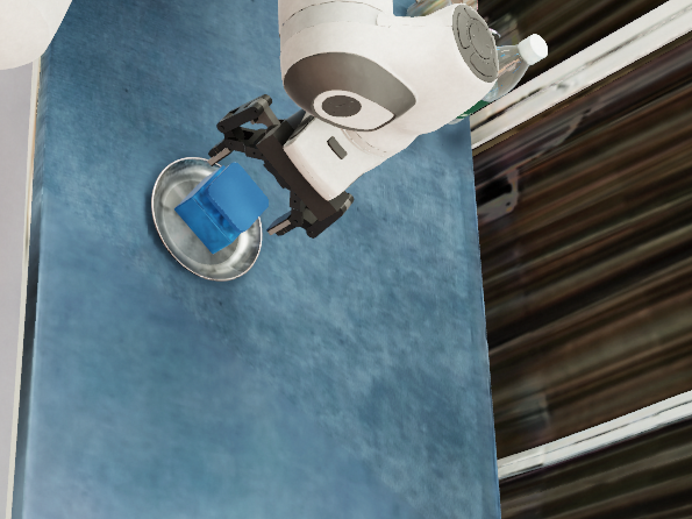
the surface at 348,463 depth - 131 centimeters
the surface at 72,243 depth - 118 centimeters
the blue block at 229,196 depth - 125 centimeters
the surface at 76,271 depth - 117 centimeters
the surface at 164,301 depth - 123 centimeters
